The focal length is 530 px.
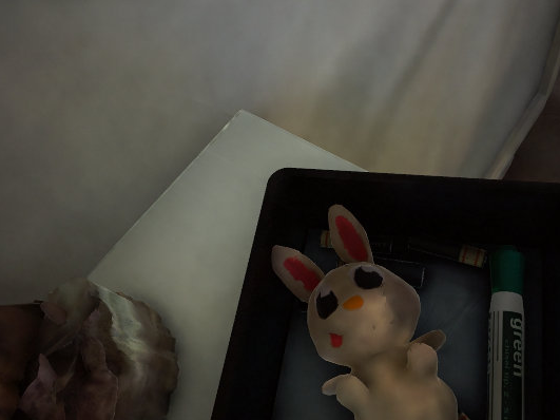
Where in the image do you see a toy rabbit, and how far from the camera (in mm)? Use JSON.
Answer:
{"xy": [375, 320], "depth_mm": 250}

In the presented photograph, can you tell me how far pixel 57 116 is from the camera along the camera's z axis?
0.289 meters

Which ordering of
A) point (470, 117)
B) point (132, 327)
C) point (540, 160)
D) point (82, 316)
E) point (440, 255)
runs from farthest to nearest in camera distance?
point (540, 160) > point (470, 117) > point (440, 255) > point (132, 327) > point (82, 316)

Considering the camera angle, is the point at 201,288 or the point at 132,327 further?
the point at 201,288

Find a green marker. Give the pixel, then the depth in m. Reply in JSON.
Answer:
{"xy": [505, 341], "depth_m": 0.268}

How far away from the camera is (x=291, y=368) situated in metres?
0.305

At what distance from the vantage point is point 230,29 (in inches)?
14.05

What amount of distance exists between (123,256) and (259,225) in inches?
4.88

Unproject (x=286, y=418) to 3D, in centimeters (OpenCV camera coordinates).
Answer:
(0.4, 11.4, 29.4)

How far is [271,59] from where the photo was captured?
1.343 feet

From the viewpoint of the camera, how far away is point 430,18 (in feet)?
2.040

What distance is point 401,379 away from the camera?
0.804ft

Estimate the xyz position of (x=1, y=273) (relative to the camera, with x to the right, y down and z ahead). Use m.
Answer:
(-0.161, 0.037, 0.314)

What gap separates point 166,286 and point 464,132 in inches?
31.85

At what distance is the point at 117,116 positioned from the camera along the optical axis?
32.0cm

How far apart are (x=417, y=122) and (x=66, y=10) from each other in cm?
57.9

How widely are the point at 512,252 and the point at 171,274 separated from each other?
211 millimetres

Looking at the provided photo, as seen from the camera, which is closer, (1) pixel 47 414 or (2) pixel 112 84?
(1) pixel 47 414

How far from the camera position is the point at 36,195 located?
305 mm
